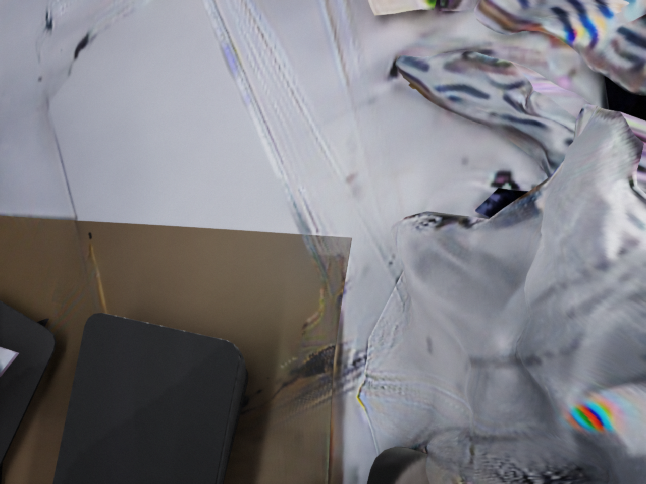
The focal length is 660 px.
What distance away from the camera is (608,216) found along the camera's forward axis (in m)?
0.29

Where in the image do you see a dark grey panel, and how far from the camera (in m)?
(220,465), 0.415 m

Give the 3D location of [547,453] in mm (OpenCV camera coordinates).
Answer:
(130, 122, 380)

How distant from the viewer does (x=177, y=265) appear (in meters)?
0.49

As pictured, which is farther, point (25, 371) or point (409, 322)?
point (25, 371)

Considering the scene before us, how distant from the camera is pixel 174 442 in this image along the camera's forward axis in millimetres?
422

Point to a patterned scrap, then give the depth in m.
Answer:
(471, 77), 0.438 m

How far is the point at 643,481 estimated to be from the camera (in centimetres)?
34.2

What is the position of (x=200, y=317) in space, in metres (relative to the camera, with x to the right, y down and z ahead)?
(-0.090, 0.055, 0.483)

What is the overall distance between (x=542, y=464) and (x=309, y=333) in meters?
0.17

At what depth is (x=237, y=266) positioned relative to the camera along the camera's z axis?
0.48 metres

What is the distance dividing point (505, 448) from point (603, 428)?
57mm

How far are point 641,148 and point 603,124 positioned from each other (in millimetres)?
28

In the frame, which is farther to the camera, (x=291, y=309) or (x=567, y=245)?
(x=291, y=309)

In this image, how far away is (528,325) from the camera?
336mm

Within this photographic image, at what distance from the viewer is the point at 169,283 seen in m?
0.49

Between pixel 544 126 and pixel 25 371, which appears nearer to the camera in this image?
pixel 544 126

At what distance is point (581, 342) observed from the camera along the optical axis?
323mm
